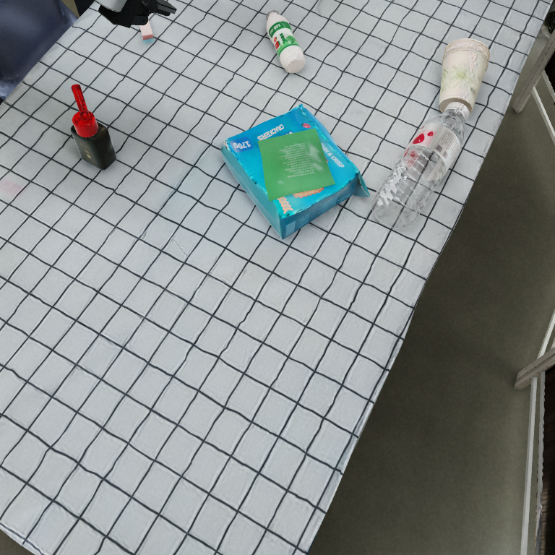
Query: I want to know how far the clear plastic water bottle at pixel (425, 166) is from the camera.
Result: ~81.0 cm
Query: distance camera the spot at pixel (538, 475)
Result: ~124.3 cm
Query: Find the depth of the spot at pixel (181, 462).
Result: ~69.5 cm
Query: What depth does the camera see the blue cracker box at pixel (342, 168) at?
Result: ~82.1 cm
